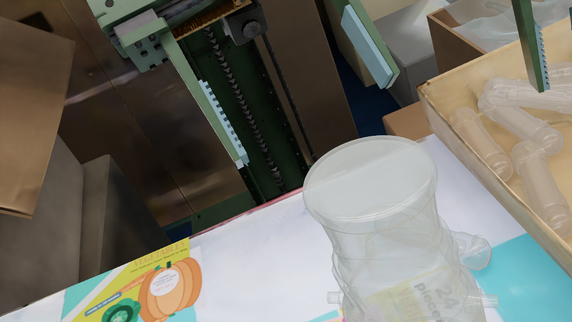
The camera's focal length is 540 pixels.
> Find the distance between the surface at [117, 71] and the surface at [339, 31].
0.94 m
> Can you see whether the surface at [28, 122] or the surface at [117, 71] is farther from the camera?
the surface at [117, 71]
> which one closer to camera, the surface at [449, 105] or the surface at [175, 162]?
the surface at [449, 105]
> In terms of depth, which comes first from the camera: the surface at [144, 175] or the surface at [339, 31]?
the surface at [144, 175]
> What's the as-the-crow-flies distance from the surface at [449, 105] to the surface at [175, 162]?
1.25 m
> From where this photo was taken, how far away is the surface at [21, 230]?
0.76 m
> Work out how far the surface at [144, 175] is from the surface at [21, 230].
0.90 m
